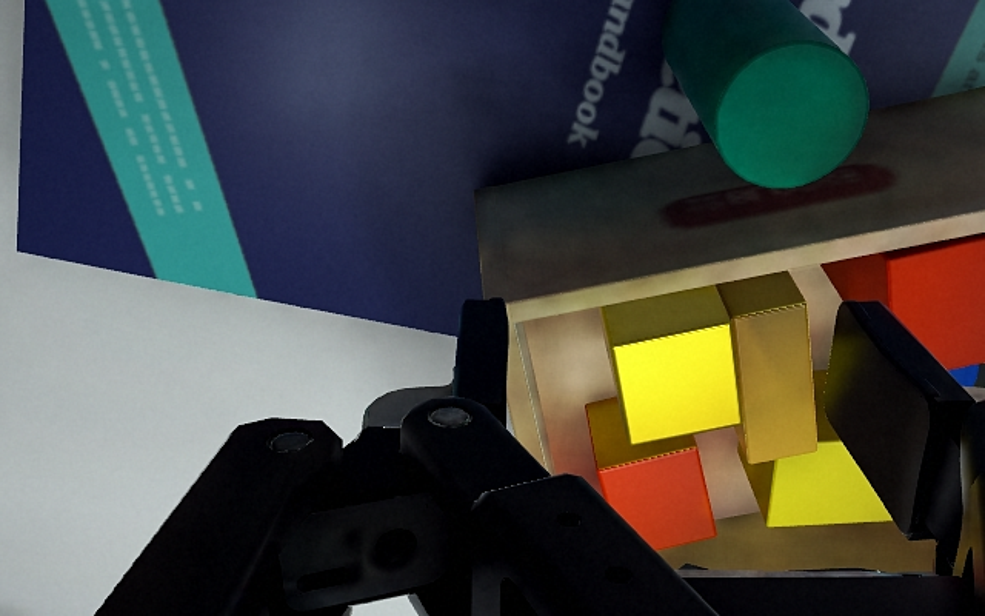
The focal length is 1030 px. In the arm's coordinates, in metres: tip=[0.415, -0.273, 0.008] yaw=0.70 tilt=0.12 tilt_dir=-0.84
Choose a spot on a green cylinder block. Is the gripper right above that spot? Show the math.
Green cylinder block: at (754, 50)
Spot straight below the gripper: (594, 131)
Gap right in the image: about 0.021 m
Gap up in the image: about 0.037 m
Image right, in the arm's axes = (cos(yaw), sin(yaw)) = (cos(0.70), sin(0.70)) = (0.765, 0.644)
Image up, in the arm's axes = (-sin(yaw), cos(yaw)) = (-0.644, 0.765)
Move = gap right * image right + gap up * image up = 0.021 * (0.765, 0.644) + 0.037 * (-0.644, 0.765) = (-0.008, 0.042) m
New position = tip + move = (0.415, -0.273) + (-0.008, 0.042) = (0.407, -0.231) m
Length of the move = sqrt((-0.008)^2 + 0.042^2) = 0.043 m
Lined up (within 0.02 m)? 0.043 >= 0.02, so no
